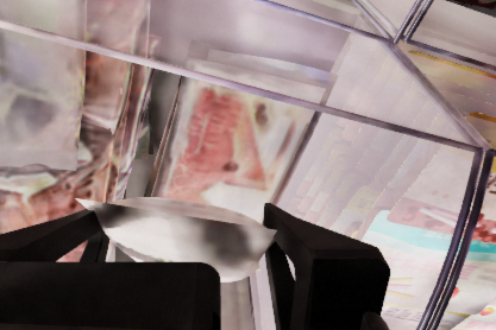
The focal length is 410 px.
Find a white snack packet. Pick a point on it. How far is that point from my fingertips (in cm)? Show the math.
Where the fingertips would meet: at (186, 215), depth ≈ 18.2 cm
White snack packet: at (163, 227), depth ≈ 15.7 cm
Forward = object depth - fingertip depth = 15.7 - 18.2 = -2.5 cm
Right of the fingertips ≈ -0.7 cm
Down from the fingertips ≈ 0.2 cm
Straight-line distance = √(forward² + right² + down²) = √((-2.5)² + (-0.7)² + 0.2²) = 2.6 cm
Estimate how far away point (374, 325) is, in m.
0.084
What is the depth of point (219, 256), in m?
0.163
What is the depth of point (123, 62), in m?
0.263
